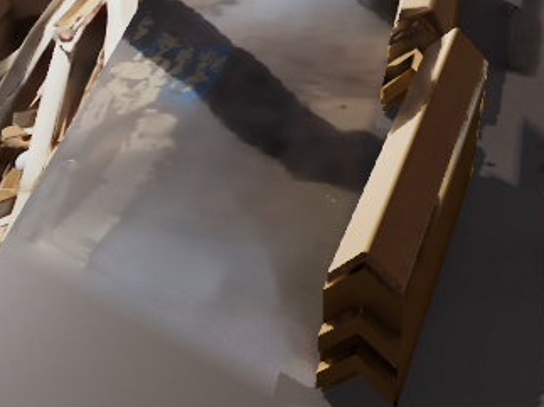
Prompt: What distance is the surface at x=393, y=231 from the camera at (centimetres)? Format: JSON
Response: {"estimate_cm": 99.6}

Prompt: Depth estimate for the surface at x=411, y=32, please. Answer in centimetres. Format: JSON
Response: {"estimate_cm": 136.6}

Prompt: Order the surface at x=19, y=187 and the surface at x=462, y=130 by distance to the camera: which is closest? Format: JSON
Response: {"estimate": "surface at x=462, y=130"}

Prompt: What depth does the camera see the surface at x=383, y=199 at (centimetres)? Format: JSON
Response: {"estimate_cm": 101.6}

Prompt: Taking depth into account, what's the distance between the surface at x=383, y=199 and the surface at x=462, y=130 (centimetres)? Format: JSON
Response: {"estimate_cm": 18.8}

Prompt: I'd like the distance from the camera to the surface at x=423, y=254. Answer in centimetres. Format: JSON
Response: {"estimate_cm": 103.7}

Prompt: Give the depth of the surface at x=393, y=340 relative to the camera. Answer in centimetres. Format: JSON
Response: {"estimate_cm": 98.8}

